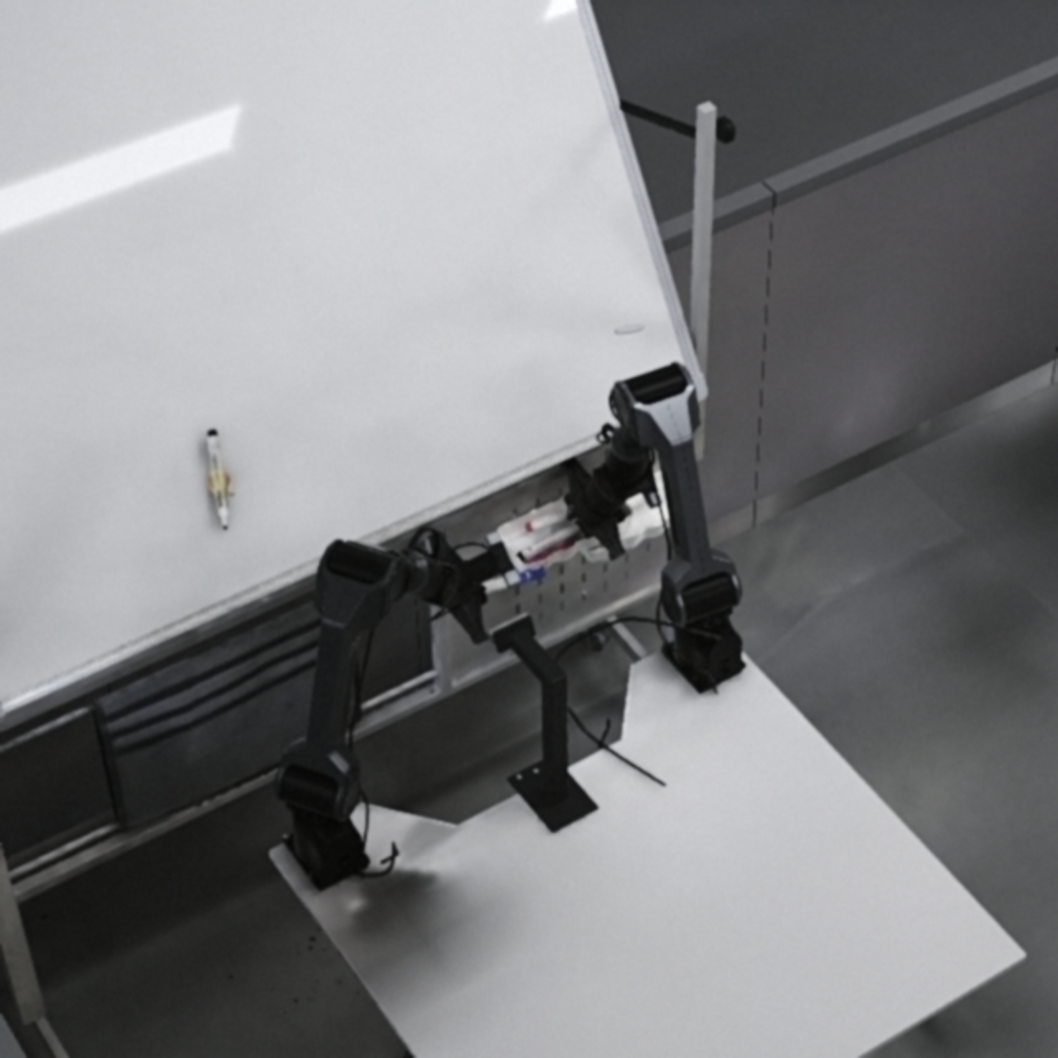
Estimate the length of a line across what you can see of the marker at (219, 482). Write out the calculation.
Actual size ~ 11.1 cm
Endpoints: (206, 435), (228, 514)
Size in pixels = sqrt((228 - 206)**2 + (514 - 435)**2) = 82 px
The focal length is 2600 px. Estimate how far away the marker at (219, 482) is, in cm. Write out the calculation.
Depth = focal length * actual size / size in pixels = 2600 * 11.1 / 82 = 352.0 cm
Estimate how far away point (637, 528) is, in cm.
390.2
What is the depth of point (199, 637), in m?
3.58
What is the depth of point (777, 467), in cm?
466.2
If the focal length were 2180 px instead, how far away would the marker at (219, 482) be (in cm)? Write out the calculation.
Depth = focal length * actual size / size in pixels = 2180 * 11.1 / 82 = 295.1 cm
